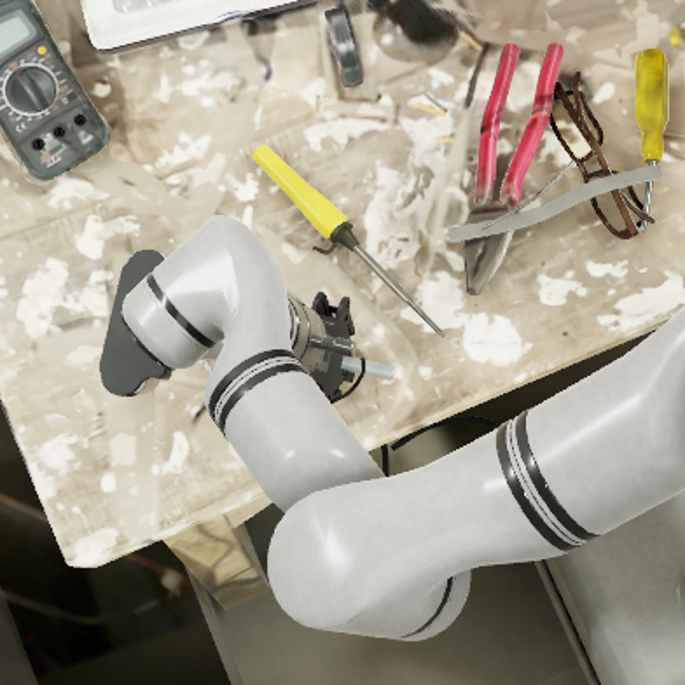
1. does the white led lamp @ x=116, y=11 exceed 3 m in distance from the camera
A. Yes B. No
B
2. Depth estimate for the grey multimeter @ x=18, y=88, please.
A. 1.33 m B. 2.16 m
A
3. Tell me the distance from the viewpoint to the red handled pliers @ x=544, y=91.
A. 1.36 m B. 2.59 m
A
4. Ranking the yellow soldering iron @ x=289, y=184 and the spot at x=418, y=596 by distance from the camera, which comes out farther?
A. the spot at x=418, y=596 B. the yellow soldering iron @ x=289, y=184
B
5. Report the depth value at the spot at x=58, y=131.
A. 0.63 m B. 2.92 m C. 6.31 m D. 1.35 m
D
